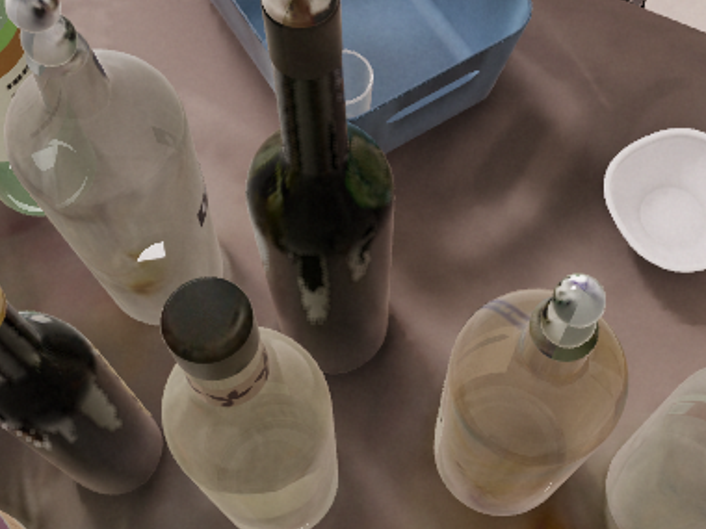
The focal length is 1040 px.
Input: Of the glass liquor bottle at 508,455 and the white square bowl at 675,205, which is a longer way from the camera?
Output: The white square bowl
Input: Of the spot at 703,175 and the spot at 69,431, which is a longer way from the camera?
Output: The spot at 703,175
Input: Of the spot at 667,186 and the spot at 36,377, which is a longer way from the camera?
Output: The spot at 667,186
Input: Distance of the spot at 383,171 from the lens?
Output: 48.1 cm
